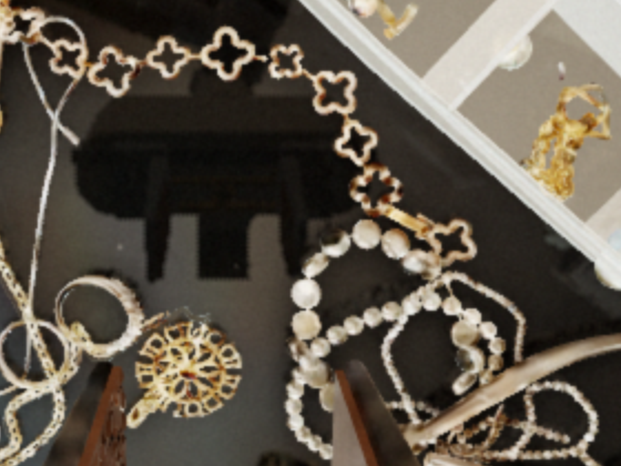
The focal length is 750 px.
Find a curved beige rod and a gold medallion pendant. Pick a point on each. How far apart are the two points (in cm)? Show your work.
Curved beige rod: at (566, 351), depth ≈ 22.7 cm
Gold medallion pendant: at (189, 367), depth ≈ 23.1 cm
Offset across the image ≈ 11.5 cm
Depth offset = 23.1 - 22.7 = 0.4 cm
Distance = sqrt(offset across the image^2 + depth offset^2) = sqrt(11.5^2 + 0.4^2) = 11.5 cm
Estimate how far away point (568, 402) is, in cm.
23.8
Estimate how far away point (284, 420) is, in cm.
24.0
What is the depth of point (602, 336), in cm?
22.8
